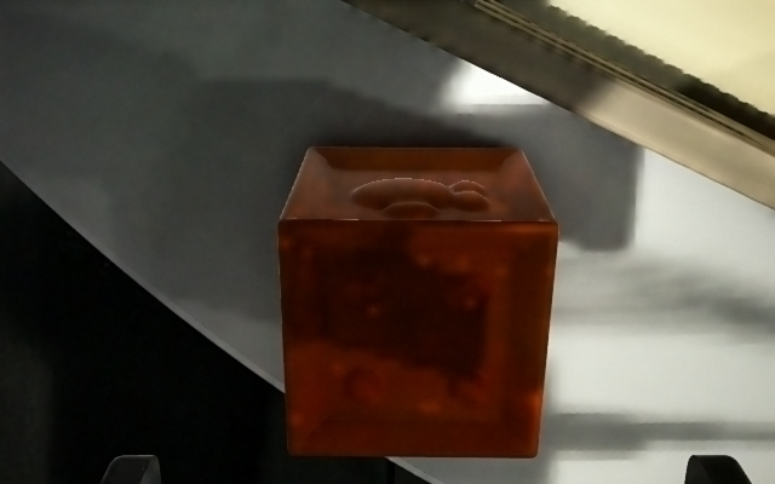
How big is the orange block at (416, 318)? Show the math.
Actual size ≈ 7.4 cm
Endpoints: (415, 457), (419, 147)
Apparent size = sqrt((419 - 415)^2 + (457 - 147)^2) = 310 px
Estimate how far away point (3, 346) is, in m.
1.065
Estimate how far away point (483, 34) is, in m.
0.145
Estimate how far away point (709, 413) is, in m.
0.236
